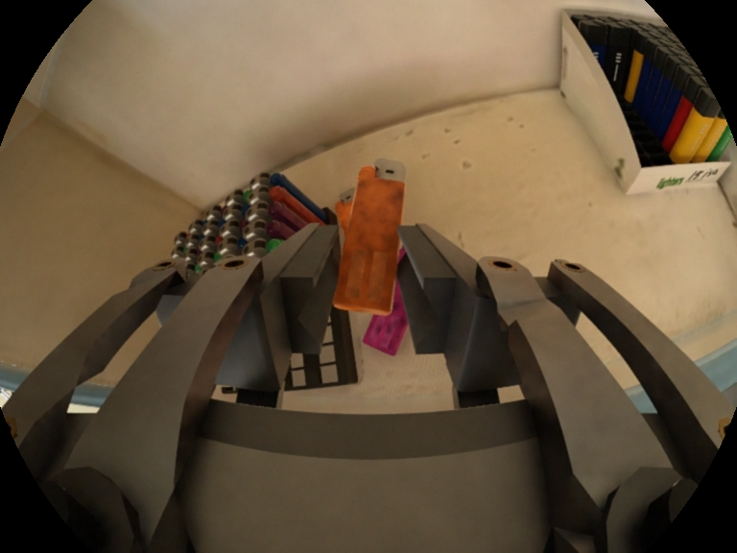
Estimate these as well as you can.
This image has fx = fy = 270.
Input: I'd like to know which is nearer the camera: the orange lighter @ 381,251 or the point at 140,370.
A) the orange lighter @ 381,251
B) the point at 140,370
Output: B)
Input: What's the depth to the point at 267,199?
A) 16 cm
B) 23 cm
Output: A)
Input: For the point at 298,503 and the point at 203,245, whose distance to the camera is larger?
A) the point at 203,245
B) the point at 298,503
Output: A)
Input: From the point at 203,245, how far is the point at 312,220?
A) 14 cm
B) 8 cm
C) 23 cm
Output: B)
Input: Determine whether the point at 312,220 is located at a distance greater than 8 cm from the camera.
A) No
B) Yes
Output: B)
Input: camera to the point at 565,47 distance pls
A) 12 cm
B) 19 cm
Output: A)
